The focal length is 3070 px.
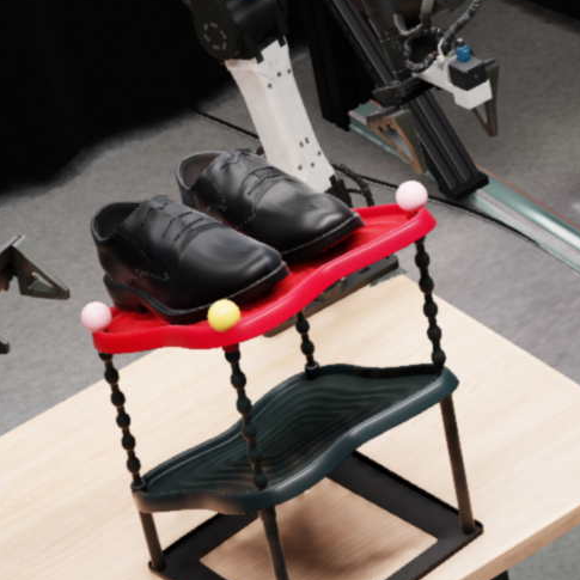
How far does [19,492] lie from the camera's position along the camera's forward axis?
3.454 meters

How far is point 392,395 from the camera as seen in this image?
3165 mm

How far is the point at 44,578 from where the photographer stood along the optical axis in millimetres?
3320

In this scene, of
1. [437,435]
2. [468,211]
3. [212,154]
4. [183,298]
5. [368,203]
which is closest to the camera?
[183,298]

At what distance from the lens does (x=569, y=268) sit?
4.839 meters

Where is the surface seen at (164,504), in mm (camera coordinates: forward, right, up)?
(3171, -130, -222)

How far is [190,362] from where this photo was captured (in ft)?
11.820

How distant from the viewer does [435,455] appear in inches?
133.01

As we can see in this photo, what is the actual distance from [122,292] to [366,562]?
0.406 meters

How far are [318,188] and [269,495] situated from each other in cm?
63.9

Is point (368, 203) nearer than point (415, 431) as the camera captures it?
No

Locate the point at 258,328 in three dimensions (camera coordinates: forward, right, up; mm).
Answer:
(2889, -29, -36)

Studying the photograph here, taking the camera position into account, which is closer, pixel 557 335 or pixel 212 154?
pixel 212 154

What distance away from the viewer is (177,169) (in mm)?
3179

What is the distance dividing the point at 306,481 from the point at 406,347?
56.4 cm

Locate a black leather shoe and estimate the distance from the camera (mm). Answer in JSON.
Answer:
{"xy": [182, 264], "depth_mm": 2995}

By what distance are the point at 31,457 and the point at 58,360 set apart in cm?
137.5

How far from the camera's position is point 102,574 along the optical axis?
3.308 metres
